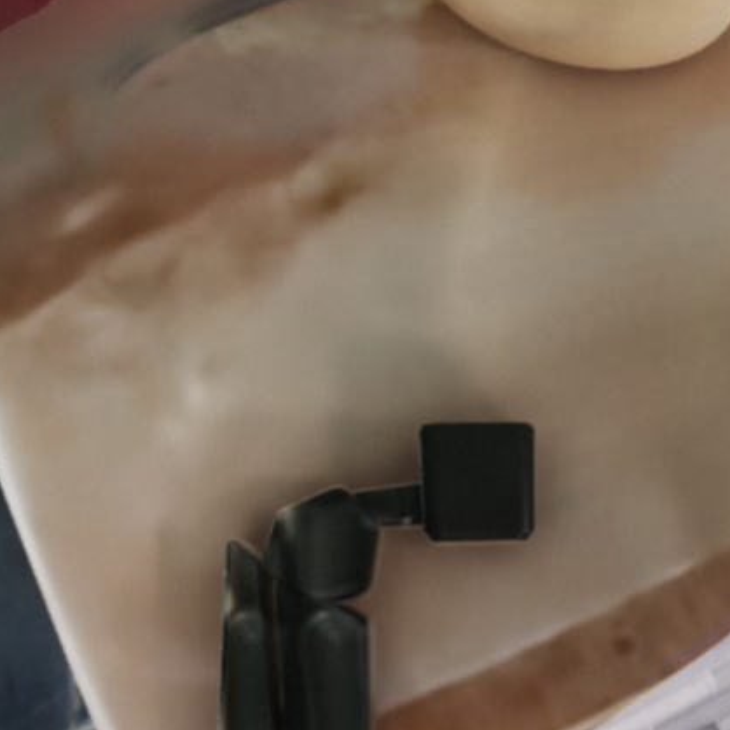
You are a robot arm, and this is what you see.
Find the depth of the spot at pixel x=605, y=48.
19.5 cm
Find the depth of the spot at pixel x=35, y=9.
12.7 cm
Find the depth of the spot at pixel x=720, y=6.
18.5 cm
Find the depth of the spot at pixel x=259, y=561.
16.1 cm
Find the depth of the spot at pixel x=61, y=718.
71.2 cm
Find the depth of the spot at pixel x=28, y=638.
69.9 cm
